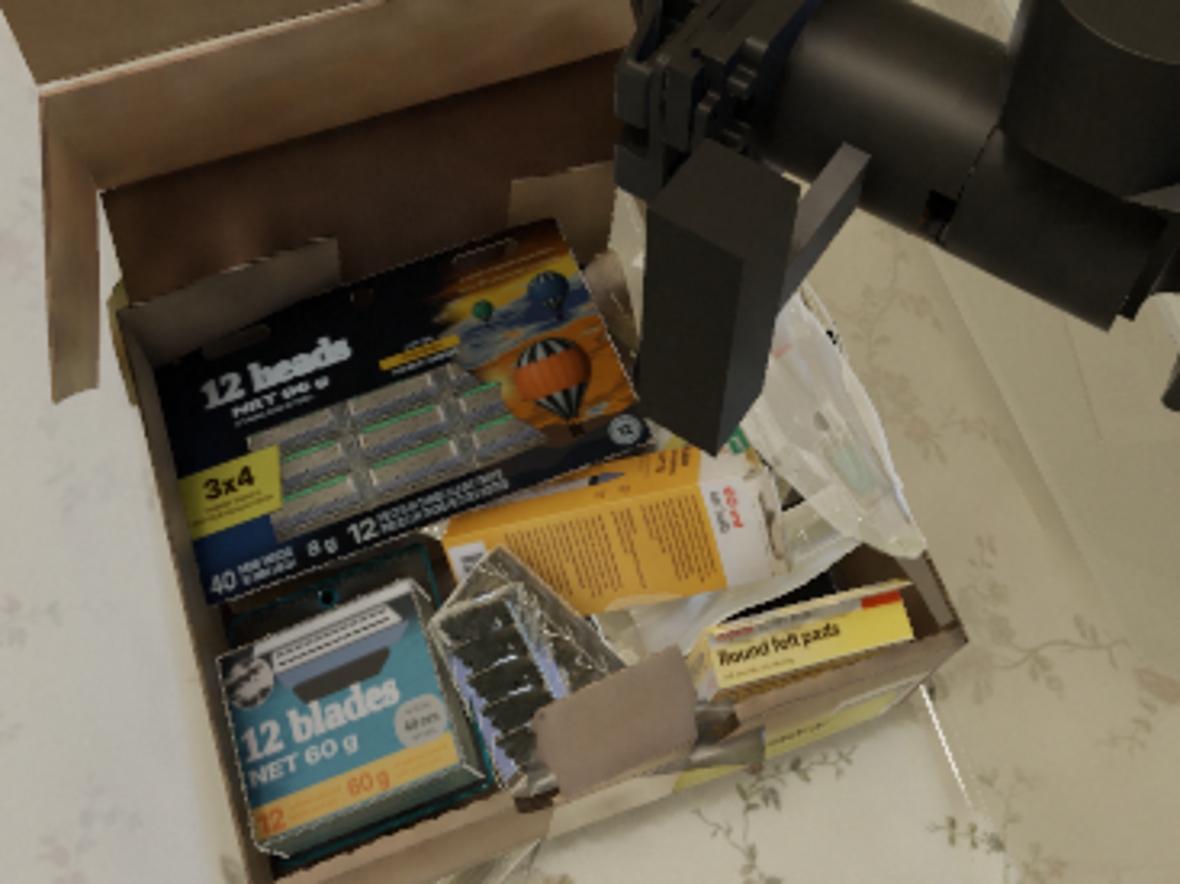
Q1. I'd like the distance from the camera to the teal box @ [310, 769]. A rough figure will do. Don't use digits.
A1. fifty-four centimetres

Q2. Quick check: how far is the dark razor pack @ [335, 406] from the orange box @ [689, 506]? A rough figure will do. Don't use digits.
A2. seventeen centimetres

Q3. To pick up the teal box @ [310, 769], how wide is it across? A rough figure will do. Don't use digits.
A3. nine centimetres

